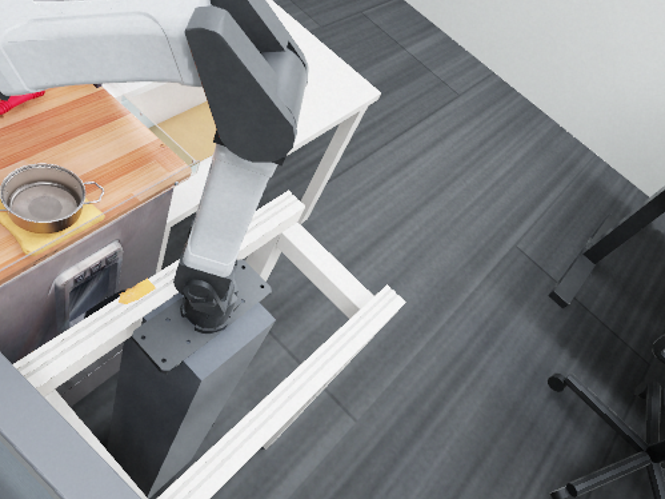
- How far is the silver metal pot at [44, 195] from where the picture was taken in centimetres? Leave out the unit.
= 75.5
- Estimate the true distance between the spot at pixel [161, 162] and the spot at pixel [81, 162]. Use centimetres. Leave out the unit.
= 11.5
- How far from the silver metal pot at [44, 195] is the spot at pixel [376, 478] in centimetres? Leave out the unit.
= 113.0
